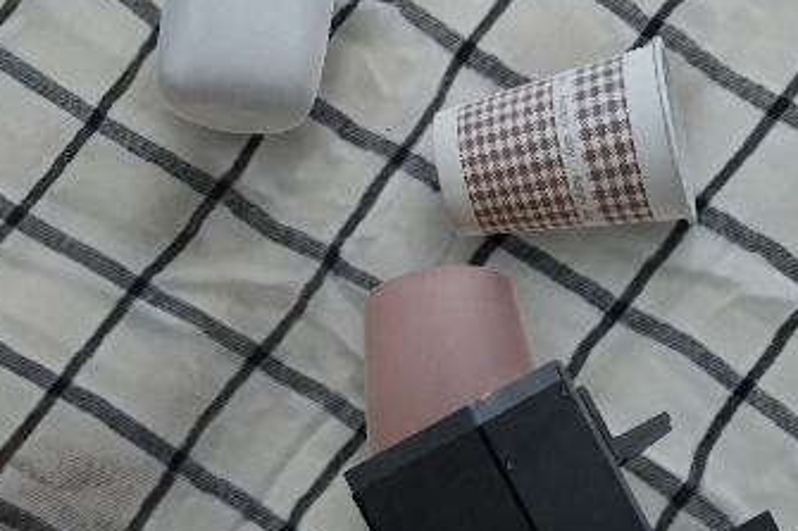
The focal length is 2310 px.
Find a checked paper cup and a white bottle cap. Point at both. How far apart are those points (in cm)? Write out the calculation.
Checked paper cup: pixel (582, 120), depth ≈ 86.6 cm
White bottle cap: pixel (220, 60), depth ≈ 88.5 cm
Offset across the image ≈ 14.0 cm
Depth offset = 88.5 - 86.6 = 1.9 cm
Total distance = √(offset across the image² + depth offset²) = √(14.0² + 1.9²) = 14.1 cm
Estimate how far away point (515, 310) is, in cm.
87.0
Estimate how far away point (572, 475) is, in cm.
63.6
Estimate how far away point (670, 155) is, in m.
0.859
